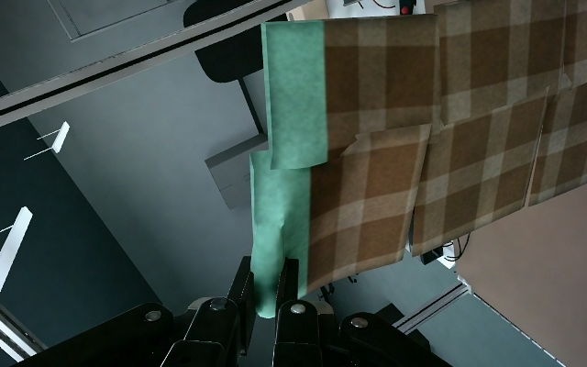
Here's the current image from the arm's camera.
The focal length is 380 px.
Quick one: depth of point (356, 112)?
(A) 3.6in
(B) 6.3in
B

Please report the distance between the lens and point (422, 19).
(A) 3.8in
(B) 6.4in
B

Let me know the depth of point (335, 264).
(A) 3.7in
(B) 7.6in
B

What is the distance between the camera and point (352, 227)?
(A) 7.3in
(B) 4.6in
A

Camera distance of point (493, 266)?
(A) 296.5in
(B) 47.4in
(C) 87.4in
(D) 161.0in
B

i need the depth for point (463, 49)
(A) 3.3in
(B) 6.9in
B

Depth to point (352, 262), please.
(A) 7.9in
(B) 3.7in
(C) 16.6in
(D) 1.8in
A

